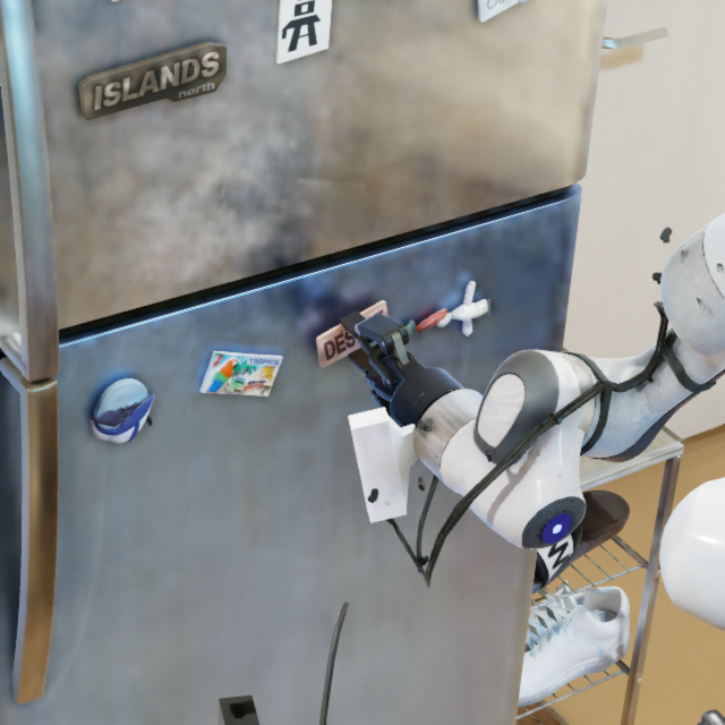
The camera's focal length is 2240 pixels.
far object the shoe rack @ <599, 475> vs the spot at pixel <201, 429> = The shoe rack @ <599, 475>
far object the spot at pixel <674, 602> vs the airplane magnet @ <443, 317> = The airplane magnet @ <443, 317>
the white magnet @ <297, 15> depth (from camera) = 2.09 meters
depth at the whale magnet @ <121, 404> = 2.20 meters
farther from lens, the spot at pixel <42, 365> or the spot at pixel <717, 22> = The spot at pixel <717, 22>
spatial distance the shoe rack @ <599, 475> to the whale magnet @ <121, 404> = 0.94 meters
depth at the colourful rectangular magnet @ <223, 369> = 2.25 meters
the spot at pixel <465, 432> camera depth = 2.14 meters
